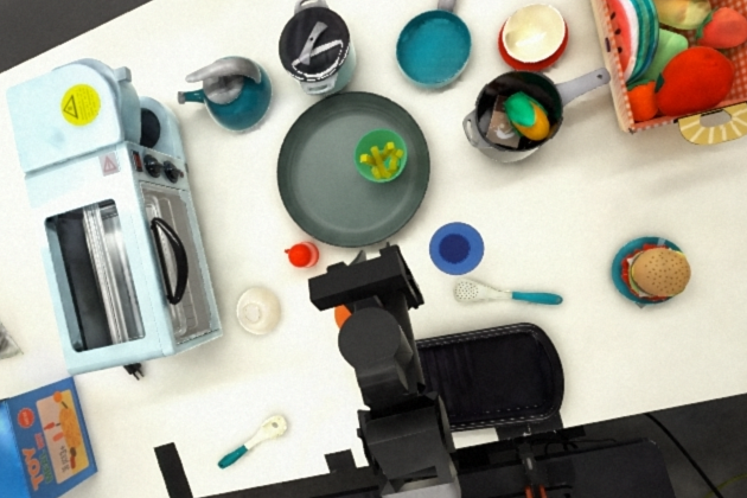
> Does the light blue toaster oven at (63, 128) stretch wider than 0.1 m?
Yes.
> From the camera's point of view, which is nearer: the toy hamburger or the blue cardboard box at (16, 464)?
The toy hamburger.
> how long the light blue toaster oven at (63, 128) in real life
0.445 m.
